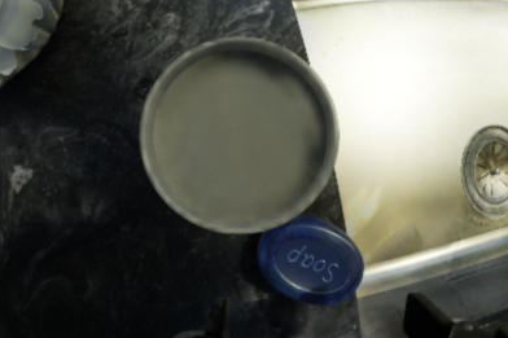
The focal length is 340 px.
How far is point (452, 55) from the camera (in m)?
0.346
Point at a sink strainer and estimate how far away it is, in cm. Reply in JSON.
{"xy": [498, 166], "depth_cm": 37.9}
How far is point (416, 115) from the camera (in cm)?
36.5
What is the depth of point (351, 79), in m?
0.359
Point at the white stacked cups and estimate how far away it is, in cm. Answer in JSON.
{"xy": [255, 101], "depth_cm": 9.8}
